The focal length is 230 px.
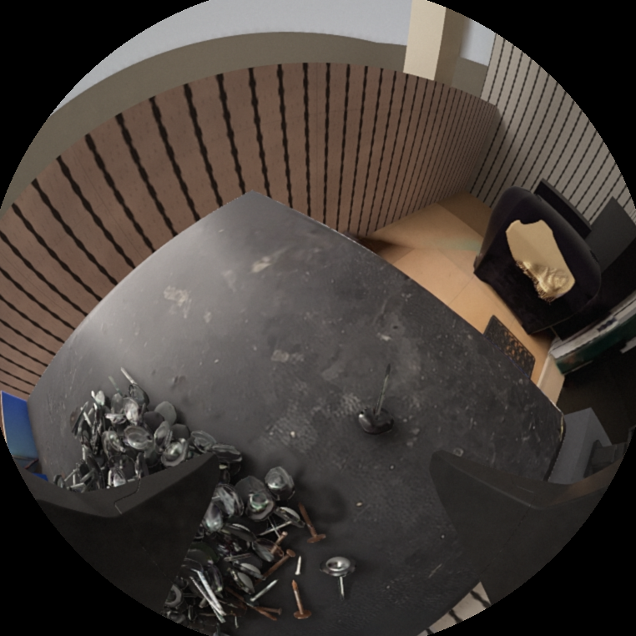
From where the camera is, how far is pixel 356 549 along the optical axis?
12.0 centimetres

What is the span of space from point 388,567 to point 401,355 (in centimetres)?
20.3

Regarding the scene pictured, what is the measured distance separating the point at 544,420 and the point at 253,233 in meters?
0.427

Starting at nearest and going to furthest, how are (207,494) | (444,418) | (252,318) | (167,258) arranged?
(207,494) < (444,418) < (252,318) < (167,258)

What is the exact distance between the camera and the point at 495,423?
0.164m

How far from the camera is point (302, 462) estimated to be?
0.158 meters

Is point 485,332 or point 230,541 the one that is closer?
point 230,541

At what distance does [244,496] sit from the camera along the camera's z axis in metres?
0.135

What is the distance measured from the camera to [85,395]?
0.168 m

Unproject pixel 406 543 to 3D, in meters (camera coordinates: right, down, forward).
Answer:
(0.074, 0.191, 0.119)

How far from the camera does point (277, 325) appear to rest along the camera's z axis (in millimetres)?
214

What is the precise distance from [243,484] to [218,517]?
3.6 centimetres

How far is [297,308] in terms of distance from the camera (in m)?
0.222

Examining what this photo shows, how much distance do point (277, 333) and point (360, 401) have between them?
3.73 inches

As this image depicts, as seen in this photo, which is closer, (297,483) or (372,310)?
(297,483)

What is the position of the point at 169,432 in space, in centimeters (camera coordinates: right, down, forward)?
(-10.7, 8.3, 12.9)

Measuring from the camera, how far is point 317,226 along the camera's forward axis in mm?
276
